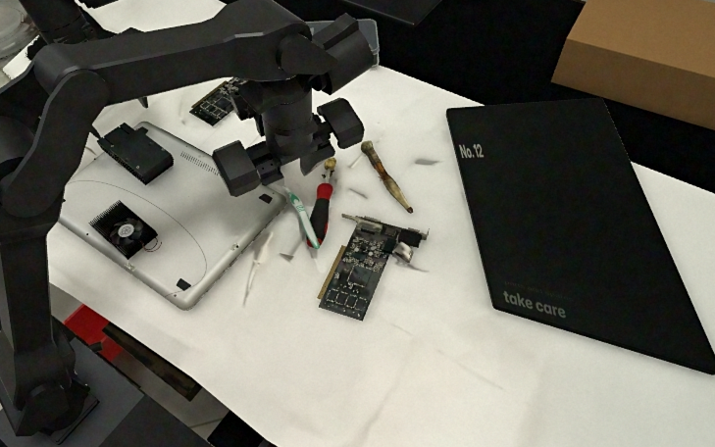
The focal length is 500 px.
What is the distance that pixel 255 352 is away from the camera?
2.113ft

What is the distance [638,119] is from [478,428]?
60.3cm

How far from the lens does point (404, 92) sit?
92.8cm

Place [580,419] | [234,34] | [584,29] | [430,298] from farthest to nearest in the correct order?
[584,29] → [430,298] → [580,419] → [234,34]

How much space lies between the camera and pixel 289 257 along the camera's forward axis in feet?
2.389

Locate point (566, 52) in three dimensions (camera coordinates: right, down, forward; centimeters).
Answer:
(35.0, -28.6, 87.6)

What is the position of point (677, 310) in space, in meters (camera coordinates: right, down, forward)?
(0.407, 0.112, 0.654)

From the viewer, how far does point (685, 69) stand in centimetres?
80.4

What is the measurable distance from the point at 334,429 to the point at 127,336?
0.327 m

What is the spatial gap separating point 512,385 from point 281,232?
382mm

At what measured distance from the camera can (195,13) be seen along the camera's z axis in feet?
3.598

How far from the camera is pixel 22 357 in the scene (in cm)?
47.7

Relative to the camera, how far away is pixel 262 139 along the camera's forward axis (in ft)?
2.852

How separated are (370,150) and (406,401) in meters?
0.407

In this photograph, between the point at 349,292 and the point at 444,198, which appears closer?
the point at 349,292

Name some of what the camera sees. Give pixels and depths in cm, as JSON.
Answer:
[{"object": "brown carton", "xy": [668, 54], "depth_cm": 82.5}, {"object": "black graphics card", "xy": [367, 237], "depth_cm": 74.0}, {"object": "flat black box", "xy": [567, 175], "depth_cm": 78.8}, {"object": "large black heatsink", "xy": [123, 144], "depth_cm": 79.7}]

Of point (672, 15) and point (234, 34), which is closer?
point (234, 34)

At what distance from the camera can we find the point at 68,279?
71.4 cm
